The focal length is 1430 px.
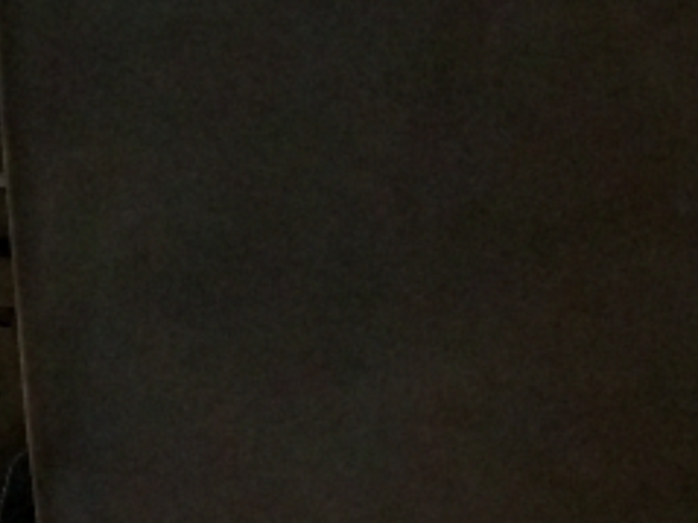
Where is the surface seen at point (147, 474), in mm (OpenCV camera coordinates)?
(-13, 14, 97)

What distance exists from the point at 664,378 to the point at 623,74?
20mm

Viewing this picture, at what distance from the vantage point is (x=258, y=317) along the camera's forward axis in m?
0.092

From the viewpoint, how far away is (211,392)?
9.4 cm

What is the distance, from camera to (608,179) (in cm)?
8.8

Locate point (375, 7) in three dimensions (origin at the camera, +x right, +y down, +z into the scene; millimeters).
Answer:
(2, -15, 84)

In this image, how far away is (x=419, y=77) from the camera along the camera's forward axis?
0.086 meters

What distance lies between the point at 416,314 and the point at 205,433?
0.053 feet

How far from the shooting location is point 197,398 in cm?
9.4

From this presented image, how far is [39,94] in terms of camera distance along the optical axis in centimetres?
8.7

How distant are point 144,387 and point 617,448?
31 mm

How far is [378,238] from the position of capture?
9.0cm

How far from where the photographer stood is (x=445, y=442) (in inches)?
3.74

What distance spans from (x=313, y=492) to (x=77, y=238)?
0.077ft

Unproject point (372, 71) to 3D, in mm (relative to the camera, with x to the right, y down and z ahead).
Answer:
(1, -11, 85)

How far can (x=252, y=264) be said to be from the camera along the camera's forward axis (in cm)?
9.0
